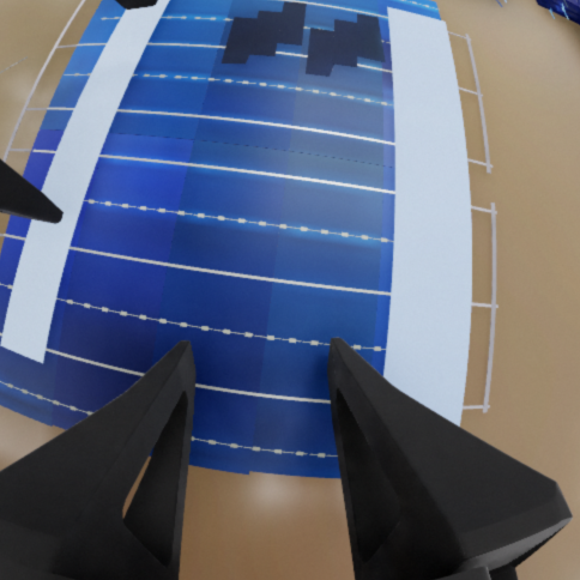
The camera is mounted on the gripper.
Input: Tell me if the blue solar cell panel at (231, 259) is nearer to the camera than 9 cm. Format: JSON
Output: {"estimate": false}
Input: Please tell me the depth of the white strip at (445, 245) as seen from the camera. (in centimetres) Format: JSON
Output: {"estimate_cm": 12.4}
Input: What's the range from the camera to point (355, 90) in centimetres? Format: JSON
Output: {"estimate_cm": 13.0}
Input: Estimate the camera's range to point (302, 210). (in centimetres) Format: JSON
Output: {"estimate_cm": 12.3}
